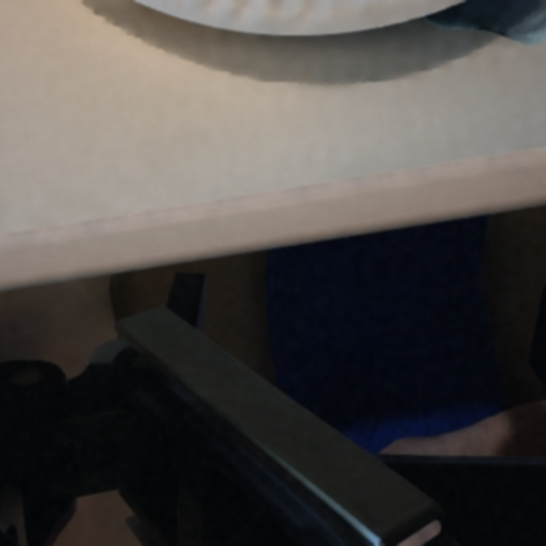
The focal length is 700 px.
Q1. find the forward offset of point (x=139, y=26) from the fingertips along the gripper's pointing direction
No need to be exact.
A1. About 7 centimetres.

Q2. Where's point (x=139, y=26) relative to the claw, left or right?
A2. Looks like left.

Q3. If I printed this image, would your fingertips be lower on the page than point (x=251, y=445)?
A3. No.

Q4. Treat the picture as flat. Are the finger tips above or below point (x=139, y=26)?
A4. In the picture, the finger tips are below point (x=139, y=26).

